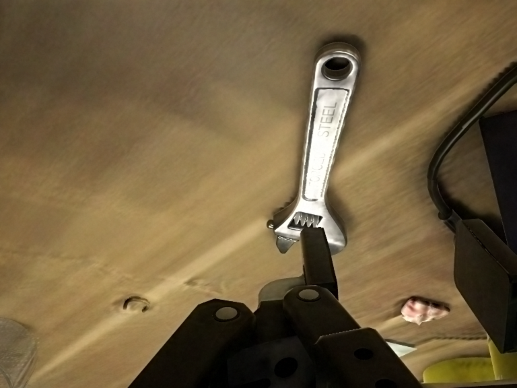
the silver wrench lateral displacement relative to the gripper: 14 millimetres left
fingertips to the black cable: 51 millimetres right, then 39 millimetres up, then 59 millimetres forward
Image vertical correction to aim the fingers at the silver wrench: up
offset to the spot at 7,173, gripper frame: 164 millimetres left, then 12 millimetres down, then 110 millimetres forward
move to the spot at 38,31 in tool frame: 120 millimetres left, then 59 millimetres up, then 57 millimetres forward
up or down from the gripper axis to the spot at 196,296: down
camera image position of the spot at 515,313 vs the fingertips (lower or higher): lower
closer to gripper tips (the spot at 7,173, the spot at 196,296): the spot at 7,173
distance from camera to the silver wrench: 235 millimetres
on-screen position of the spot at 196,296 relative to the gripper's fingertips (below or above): below
